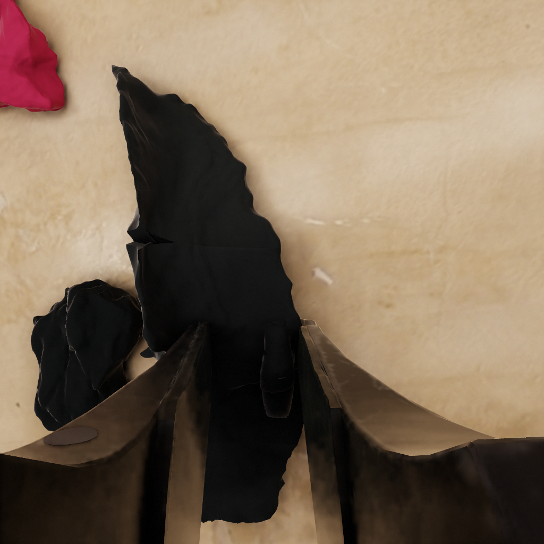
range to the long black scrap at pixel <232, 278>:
138 mm
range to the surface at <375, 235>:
157 mm
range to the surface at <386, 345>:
161 mm
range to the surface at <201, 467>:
121 mm
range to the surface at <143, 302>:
124 mm
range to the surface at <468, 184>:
149 mm
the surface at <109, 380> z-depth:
172 mm
